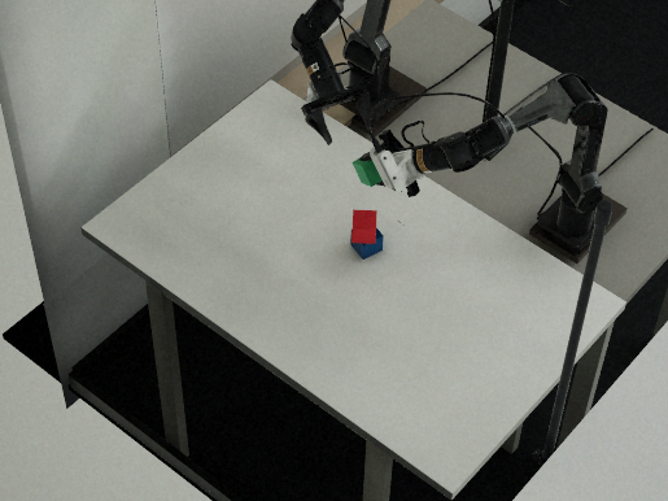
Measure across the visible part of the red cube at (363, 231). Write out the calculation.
Real size ≈ 7.1 cm
Opposite edges: (363, 243), (365, 210)
Size in pixels = √((365 - 363)² + (243 - 210)²) = 33 px
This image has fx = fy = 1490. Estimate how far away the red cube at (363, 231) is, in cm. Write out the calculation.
Distance from the camera = focal length · real size / size in pixels = 1490 · 7.1 / 33 = 320.6 cm
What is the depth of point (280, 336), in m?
3.02
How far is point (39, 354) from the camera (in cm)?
384.3
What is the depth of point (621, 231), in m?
3.31
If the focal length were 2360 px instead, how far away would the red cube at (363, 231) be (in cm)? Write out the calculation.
Distance from the camera = focal length · real size / size in pixels = 2360 · 7.1 / 33 = 507.8 cm
